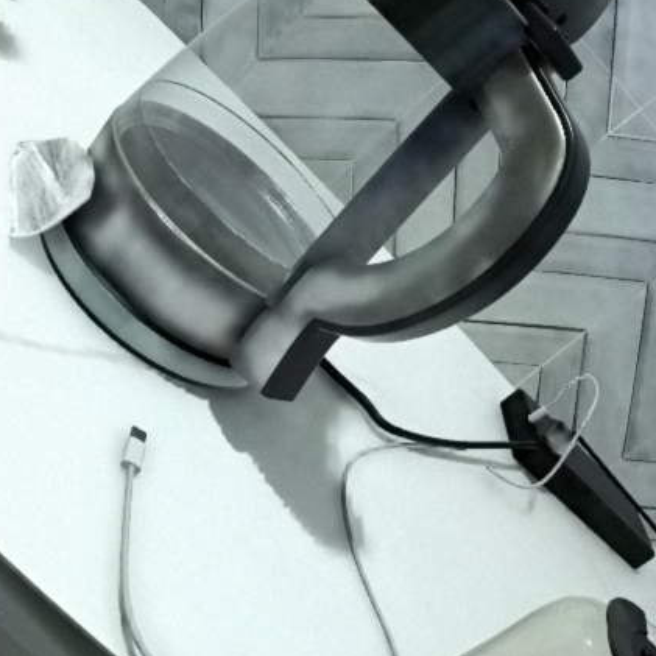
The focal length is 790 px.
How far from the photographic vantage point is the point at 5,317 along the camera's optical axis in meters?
0.32

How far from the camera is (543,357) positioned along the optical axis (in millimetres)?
830

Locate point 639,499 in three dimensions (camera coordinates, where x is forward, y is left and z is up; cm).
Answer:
(85.4, -36.5, -19.6)

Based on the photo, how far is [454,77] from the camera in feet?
1.06

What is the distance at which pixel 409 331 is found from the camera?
13.04 inches

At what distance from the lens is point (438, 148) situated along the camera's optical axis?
0.34 m

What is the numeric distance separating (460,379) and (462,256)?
41.8 cm

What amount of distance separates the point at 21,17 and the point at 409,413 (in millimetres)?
421

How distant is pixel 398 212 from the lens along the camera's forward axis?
1.181ft

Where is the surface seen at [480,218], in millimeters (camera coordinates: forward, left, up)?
(312, -60, 45)

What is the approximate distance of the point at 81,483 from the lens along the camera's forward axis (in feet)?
0.94

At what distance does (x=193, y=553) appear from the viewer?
11.93 inches

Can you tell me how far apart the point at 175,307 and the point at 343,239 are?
0.08 meters

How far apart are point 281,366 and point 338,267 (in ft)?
0.17

